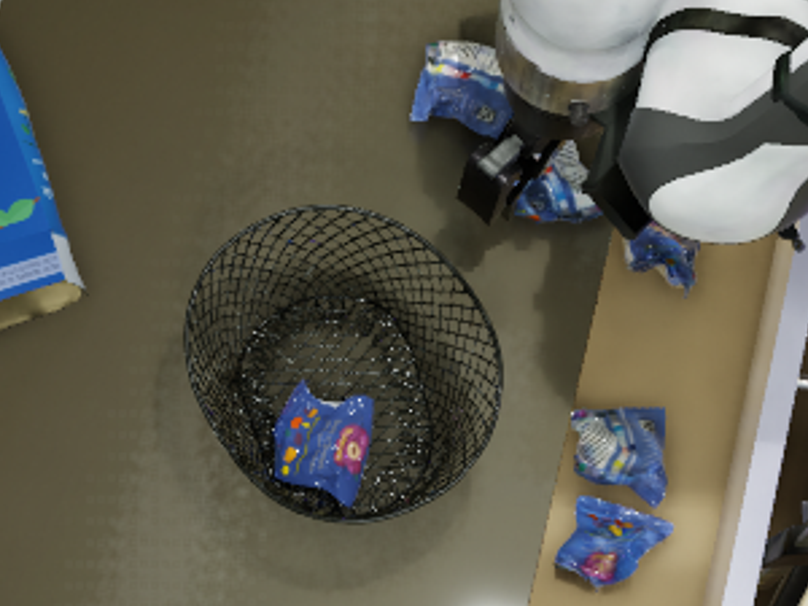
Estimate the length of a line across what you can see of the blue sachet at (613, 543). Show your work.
True size ≈ 6.4 cm
Edge pixels: (595, 592), (627, 509)
Apparent size = sqrt((627 - 595)^2 + (592 - 509)^2) = 89 px
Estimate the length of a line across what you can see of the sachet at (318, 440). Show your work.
True size ≈ 6.0 cm
Edge pixels: (275, 428), (368, 454)
Apparent size = sqrt((368 - 275)^2 + (454 - 428)^2) = 97 px
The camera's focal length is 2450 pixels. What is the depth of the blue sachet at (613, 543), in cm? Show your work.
Depth = focal length * true size / apparent size = 2450 * 6.4 / 89 = 176.2 cm
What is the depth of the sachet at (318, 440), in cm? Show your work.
Depth = focal length * true size / apparent size = 2450 * 6.0 / 97 = 151.5 cm
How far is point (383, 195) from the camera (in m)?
1.57
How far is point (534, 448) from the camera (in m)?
1.53
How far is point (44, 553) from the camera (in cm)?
151.7
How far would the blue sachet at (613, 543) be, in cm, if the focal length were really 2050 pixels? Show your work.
Depth = focal length * true size / apparent size = 2050 * 6.4 / 89 = 147.4 cm
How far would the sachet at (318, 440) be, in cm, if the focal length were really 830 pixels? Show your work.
Depth = focal length * true size / apparent size = 830 * 6.0 / 97 = 51.3 cm
